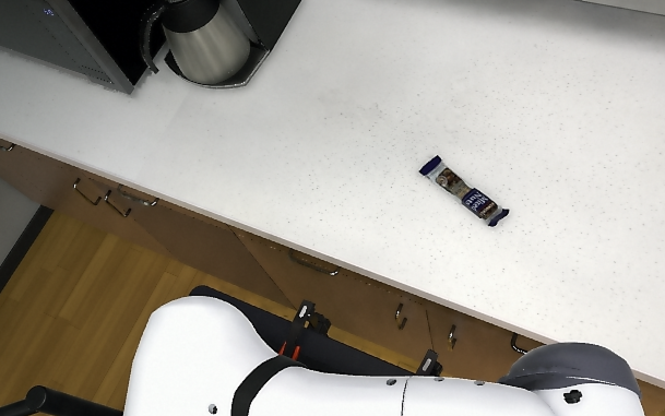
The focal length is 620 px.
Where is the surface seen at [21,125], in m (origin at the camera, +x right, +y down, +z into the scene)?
(-0.667, -0.178, 1.305)

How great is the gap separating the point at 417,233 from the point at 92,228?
1.558m

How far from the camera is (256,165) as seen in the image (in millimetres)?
1144

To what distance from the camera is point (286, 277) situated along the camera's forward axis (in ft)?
4.870

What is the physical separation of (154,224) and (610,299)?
3.670 feet

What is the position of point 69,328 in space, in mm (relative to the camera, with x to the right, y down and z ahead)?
(-890, 406, 2047)

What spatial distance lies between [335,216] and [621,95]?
1.717ft

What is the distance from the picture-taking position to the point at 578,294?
93.3 cm

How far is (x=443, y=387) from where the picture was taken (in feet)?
1.462

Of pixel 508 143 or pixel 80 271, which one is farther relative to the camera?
pixel 80 271

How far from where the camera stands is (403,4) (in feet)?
4.087

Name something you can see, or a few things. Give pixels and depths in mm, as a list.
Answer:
- low door (233, 257): 1542 mm
- snack bar (482, 208): 1001 mm
- steel coffee carafe (191, 22): 1112 mm

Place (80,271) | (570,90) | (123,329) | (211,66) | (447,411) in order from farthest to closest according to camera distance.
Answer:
(80,271), (123,329), (211,66), (570,90), (447,411)

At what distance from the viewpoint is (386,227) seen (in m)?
1.039

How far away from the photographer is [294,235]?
1065 millimetres

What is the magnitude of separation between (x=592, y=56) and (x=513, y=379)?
78.7cm

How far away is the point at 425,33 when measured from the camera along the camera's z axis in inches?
47.40

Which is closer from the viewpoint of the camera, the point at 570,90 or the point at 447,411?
the point at 447,411
